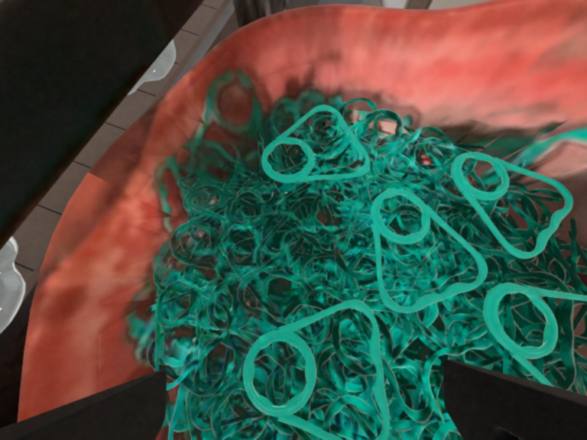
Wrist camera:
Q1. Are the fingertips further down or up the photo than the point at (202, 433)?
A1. up

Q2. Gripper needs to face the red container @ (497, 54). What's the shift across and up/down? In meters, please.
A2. right: 0.120 metres and up: 0.153 metres

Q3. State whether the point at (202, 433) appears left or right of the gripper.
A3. left

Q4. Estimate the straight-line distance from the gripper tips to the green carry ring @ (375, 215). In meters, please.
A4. 0.085 metres

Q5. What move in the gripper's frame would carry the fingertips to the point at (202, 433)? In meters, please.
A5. left: 0.065 metres, down: 0.092 metres and forward: 0.080 metres

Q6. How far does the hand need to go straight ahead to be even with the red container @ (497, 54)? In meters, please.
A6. 0.055 metres

